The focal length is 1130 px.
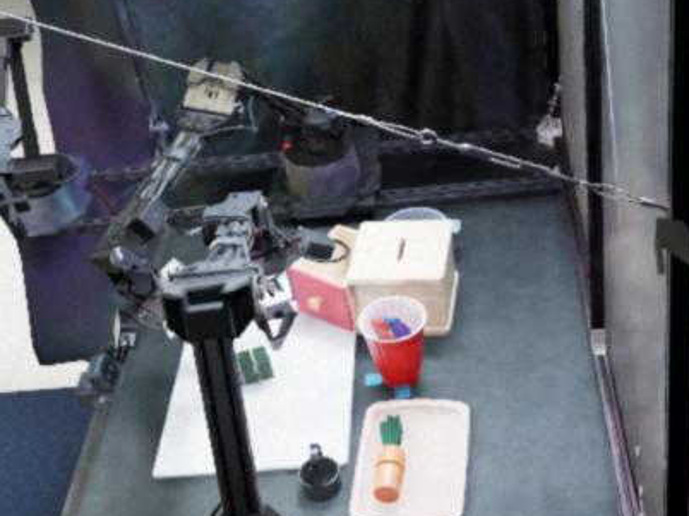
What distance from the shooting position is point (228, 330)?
1.183 meters

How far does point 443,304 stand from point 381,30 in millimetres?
601

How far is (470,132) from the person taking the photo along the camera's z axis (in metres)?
2.160

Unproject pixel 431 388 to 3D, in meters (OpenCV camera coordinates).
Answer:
(0.127, 0.191, 1.658)

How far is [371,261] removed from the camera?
5.678ft

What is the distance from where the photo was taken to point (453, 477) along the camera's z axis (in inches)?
59.62

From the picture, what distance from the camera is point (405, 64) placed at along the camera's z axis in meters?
2.086

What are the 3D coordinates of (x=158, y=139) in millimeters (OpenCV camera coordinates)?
(-357, -227, 2178)

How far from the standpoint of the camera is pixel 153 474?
5.234ft

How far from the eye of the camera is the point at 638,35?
3.501 ft

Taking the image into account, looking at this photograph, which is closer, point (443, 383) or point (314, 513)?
point (314, 513)

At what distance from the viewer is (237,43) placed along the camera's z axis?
208.3cm

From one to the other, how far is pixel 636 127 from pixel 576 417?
1.841 feet

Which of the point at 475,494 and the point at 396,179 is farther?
the point at 396,179

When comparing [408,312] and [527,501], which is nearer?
[527,501]

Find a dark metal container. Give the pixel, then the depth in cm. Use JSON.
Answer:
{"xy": [307, 470], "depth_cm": 154.8}

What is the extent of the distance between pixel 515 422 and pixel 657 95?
701 millimetres

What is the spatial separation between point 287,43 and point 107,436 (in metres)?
0.828
